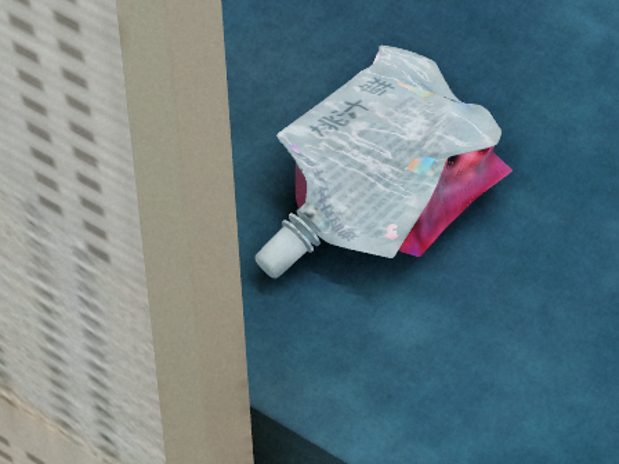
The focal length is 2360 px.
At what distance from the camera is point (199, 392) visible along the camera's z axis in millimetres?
984

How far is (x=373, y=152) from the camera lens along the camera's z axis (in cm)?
112.3

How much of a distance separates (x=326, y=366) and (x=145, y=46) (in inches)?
12.19

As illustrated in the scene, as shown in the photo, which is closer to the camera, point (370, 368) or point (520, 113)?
point (370, 368)

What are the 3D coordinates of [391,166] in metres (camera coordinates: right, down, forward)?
(0.039, -0.031, 1.122)

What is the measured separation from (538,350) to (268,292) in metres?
0.129

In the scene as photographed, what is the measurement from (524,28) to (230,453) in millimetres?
307

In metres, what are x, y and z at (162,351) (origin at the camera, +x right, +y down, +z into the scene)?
(-0.061, 0.049, 0.978)

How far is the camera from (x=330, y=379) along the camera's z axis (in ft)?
3.565

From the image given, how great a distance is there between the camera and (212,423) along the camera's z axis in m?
1.004

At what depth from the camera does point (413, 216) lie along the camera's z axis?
1.105m

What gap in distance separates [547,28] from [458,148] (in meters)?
0.121

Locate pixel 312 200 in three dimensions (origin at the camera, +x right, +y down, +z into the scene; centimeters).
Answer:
(0.2, -1.5, 111.6)

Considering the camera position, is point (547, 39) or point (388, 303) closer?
point (388, 303)

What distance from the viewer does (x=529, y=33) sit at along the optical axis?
1208 millimetres

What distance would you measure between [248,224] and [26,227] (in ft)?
0.566

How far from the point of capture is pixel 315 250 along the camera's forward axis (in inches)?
44.41

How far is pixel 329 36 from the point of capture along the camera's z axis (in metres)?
1.205

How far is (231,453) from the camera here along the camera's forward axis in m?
1.028

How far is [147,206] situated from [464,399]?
243 millimetres

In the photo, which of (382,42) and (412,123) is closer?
(412,123)
